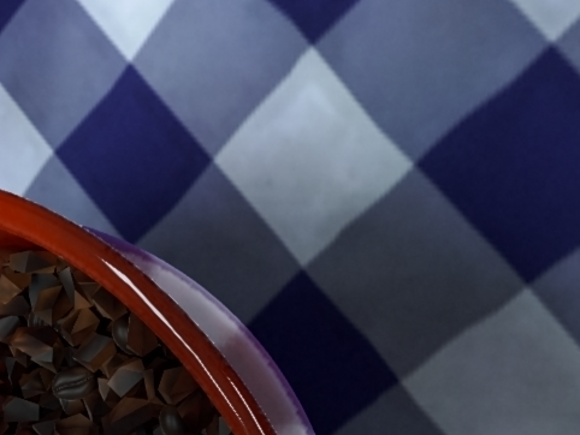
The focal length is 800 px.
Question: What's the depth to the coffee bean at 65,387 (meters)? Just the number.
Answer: 0.181

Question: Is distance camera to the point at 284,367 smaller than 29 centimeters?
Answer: yes

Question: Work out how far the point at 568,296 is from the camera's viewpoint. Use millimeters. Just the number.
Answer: 192

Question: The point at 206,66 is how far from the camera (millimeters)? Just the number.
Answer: 224

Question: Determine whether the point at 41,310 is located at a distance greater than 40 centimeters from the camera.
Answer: no

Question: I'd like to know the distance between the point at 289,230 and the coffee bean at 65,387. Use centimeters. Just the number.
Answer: 7.4

